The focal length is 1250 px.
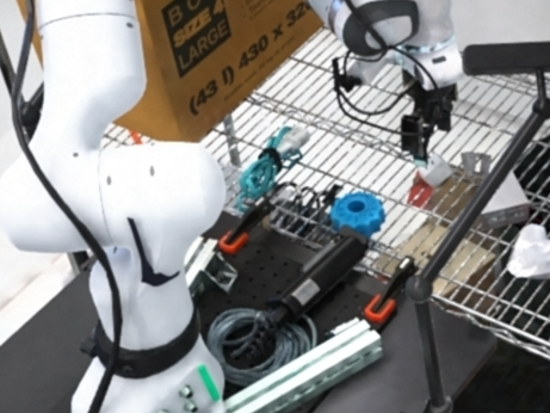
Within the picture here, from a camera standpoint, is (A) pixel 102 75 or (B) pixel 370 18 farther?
(B) pixel 370 18

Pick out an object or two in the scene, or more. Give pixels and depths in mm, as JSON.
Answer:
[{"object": "black cylinder", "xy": [315, 284], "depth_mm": 1729}, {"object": "teal cable", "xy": [301, 137], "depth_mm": 2048}]

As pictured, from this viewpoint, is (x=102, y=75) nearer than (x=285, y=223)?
Yes

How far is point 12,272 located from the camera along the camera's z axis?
9.788 feet

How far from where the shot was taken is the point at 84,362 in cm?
175.3

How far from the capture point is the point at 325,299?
176.0 cm

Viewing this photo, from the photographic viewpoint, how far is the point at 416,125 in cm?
183.2

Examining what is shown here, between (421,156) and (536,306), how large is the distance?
0.399 metres

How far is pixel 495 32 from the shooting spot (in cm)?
301.7

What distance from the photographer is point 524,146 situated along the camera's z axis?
141.9cm

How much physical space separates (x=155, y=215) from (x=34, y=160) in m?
0.141

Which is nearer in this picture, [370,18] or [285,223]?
[370,18]

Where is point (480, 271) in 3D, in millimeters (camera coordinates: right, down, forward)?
(350, 111, 2115)

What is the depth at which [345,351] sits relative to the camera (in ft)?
5.350

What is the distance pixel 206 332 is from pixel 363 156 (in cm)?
144.3

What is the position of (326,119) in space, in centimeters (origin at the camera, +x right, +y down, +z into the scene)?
(8.8, -14.7, 213.5)

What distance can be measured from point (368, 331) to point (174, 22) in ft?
2.069

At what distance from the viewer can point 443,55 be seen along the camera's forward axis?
1.774m
